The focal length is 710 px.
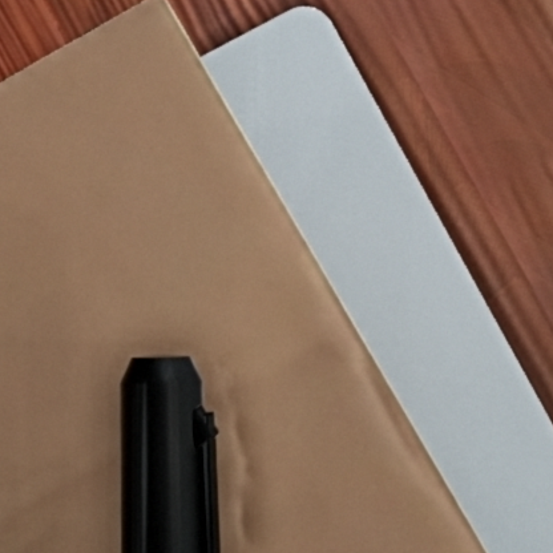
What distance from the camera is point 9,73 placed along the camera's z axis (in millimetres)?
262

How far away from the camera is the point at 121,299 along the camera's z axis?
127 mm

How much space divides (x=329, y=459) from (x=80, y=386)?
0.047 m

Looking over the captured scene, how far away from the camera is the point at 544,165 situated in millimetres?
274

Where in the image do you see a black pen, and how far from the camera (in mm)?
(168, 464), 91 mm

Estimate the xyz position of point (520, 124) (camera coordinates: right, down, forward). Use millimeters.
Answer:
(89, -56, 274)

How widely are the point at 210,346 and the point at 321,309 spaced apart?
0.069 ft

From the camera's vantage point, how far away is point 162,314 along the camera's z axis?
5.01 inches

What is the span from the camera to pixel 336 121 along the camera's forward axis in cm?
25.0

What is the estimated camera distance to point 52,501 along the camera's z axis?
123 mm

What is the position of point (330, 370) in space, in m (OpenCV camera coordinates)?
(0.009, 0.017, 0.128)

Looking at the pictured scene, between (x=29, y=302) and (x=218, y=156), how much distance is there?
44 millimetres

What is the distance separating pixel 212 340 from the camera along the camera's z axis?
5.01 inches

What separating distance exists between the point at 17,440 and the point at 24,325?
21 millimetres

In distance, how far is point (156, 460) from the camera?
9.1cm
